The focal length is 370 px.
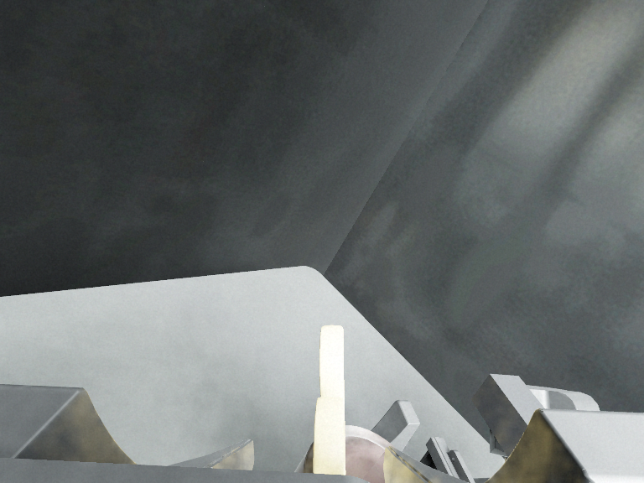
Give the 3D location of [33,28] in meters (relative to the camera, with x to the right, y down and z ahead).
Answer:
(-0.368, -0.272, 0.469)

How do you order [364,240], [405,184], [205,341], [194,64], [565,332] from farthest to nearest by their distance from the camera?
[364,240] > [405,184] > [565,332] > [194,64] > [205,341]

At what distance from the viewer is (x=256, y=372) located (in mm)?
373

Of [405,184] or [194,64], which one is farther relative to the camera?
[405,184]

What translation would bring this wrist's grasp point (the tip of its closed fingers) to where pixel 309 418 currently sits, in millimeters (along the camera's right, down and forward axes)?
(-11, 88, 210)

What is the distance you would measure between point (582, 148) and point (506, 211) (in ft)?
0.751

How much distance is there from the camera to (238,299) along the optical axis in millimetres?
456

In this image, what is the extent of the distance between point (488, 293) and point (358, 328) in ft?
2.205

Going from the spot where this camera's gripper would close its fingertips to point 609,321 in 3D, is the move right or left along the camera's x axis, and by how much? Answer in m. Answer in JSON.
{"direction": "right", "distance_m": 0.691}

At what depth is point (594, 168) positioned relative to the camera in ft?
2.944

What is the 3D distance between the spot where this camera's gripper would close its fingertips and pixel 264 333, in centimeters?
29.1

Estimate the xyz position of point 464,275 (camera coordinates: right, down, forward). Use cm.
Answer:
(42.4, 10.1, 109.5)

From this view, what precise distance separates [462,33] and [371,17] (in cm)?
40.2

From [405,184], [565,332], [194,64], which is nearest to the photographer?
[194,64]

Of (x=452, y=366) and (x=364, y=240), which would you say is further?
(x=364, y=240)

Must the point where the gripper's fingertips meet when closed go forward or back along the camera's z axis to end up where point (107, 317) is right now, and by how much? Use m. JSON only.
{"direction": "forward", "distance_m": 0.197}

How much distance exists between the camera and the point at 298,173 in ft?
3.192

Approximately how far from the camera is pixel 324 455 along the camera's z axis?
132 millimetres

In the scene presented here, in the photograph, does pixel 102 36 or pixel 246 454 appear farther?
pixel 102 36

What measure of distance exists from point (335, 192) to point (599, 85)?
0.712 meters

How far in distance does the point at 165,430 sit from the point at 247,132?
2.064 feet

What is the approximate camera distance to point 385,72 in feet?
3.114

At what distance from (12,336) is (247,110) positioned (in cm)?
58.3

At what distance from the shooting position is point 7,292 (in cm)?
65.7

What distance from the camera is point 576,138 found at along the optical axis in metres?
0.919

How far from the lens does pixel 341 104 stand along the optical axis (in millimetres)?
917

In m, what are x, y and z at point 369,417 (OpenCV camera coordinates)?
(0.051, 0.189, 0.396)
